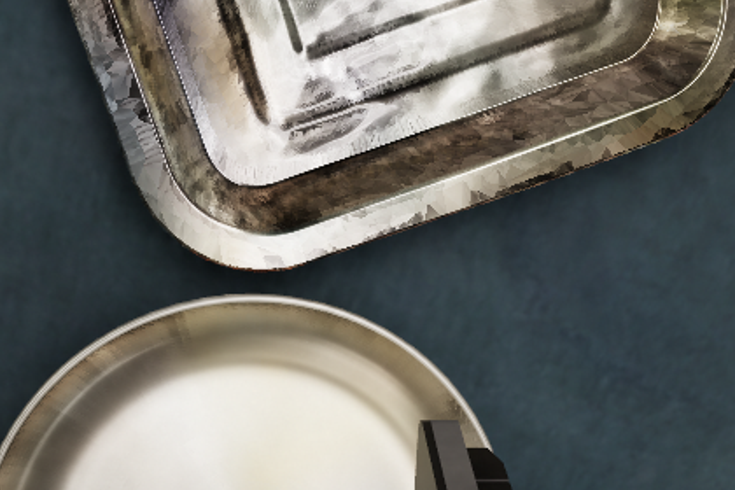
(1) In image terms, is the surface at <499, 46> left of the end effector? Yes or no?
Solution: No
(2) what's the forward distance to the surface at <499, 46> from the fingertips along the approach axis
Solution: I'd say 15.1 centimetres.
